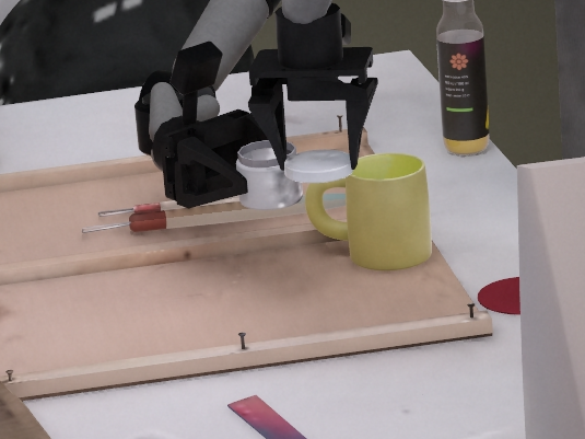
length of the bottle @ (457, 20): 0.17 metres
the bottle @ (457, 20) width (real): 0.05 metres
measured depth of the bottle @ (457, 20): 2.99 metres
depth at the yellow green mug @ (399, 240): 2.71 metres
